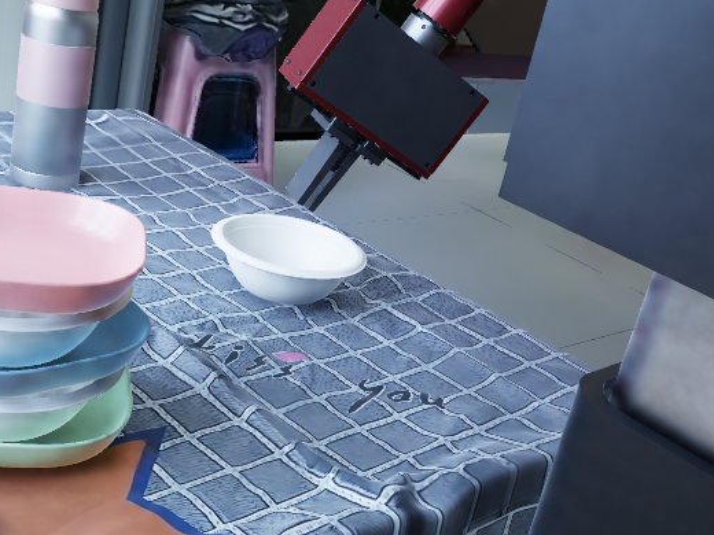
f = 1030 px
[INFO] distance the spot at pixel (x=330, y=472) to the white bowl seen at (x=282, y=259): 34 centimetres
[INFO] nearer the camera, the bottle seen at (x=39, y=158) or the spot at pixel (x=273, y=69): The bottle seen at (x=39, y=158)
[INFO] line length the spot at pixel (x=114, y=410) to the bottle seen at (x=39, y=158): 43 centimetres
